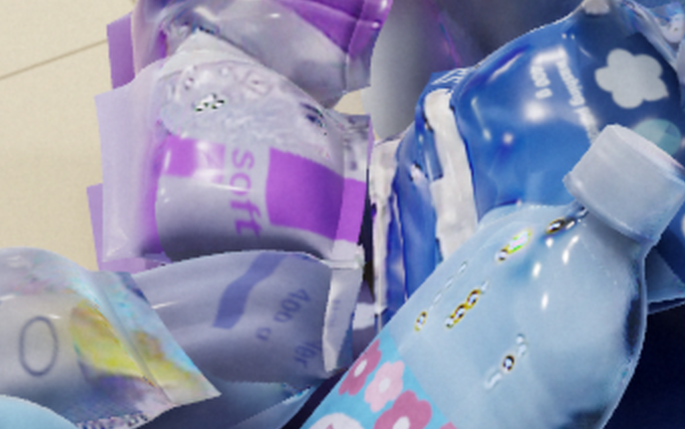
<question>Compute the norm of the vector from the light blue bottle at (555, 369) to the purple bag at (307, 39). A rough figure will do. Say it as you would aloud.</question>
<answer>nineteen centimetres</answer>
<question>depth of the light blue bottle at (555, 369)
A rough figure will do. Say it as you would aloud.</question>
<answer>thirty-five centimetres</answer>
<question>Distance of the purple bag at (307, 39) from the lens? A rough figure will do. Say it as you would aloud.</question>
<answer>fifty centimetres</answer>
<question>What depth does the camera see the point at (359, 174) at? A rough figure will do. Say it as you would aloud.</question>
<answer>forty-nine centimetres</answer>
<question>Checking: how far is the point at (536, 274) from the point at (303, 333)? A rough figure will do. Say it as you would aloud.</question>
<answer>nine centimetres</answer>
<question>depth check: the point at (536, 274) beyond the point at (142, 170)? Reply YES or NO.</question>
<answer>NO</answer>
